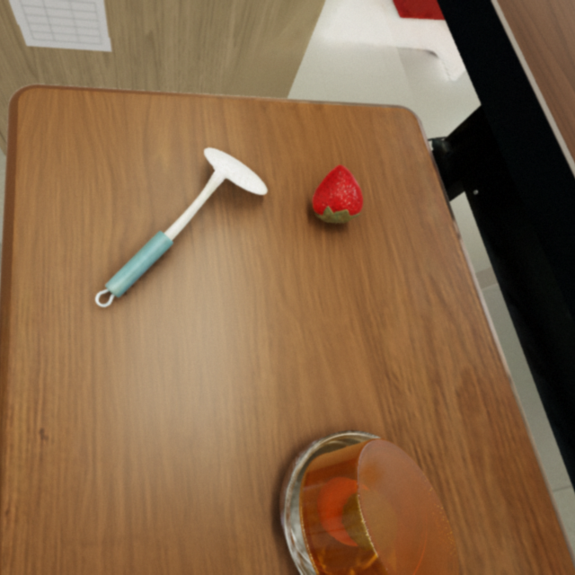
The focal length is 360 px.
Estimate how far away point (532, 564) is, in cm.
26.3
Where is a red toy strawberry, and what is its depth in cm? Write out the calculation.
Position in the image: (337, 199)
Edge pixels: (321, 182), (356, 217)
Apparent size = sqrt((356 - 321)^2 + (217 - 182)^2) = 49 px
Real size ≈ 4.0 cm
Distance = focal length * real size / apparent size = 360 * 4.0 / 49 = 29.4 cm
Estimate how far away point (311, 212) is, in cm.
32.0
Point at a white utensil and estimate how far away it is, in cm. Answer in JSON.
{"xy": [254, 185], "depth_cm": 28.5}
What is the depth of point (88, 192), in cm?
28.4
